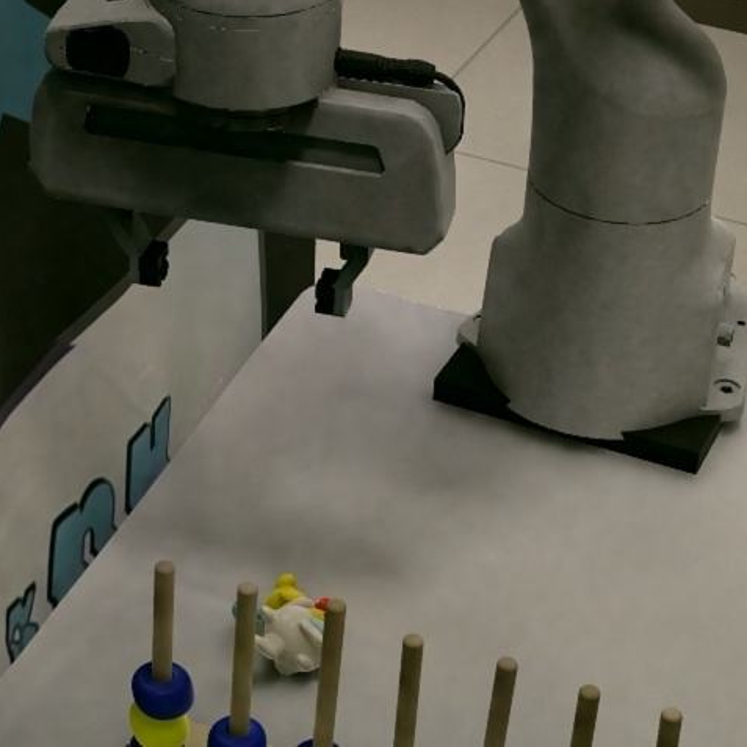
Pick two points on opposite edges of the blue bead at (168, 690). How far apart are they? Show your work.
Actual size ≈ 2.9 cm
Endpoints: (131, 690), (193, 690)
Apparent size = 193 − 131 = 62 px
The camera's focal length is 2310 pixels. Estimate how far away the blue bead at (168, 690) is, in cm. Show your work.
Depth = focal length × actual size / apparent size = 2310 × 2.9 / 62 = 108.0 cm
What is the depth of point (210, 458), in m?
1.359
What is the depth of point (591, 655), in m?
1.234
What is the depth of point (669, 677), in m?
1.223
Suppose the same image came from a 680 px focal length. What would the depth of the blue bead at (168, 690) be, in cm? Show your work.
Depth = focal length × actual size / apparent size = 680 × 2.9 / 62 = 31.8 cm
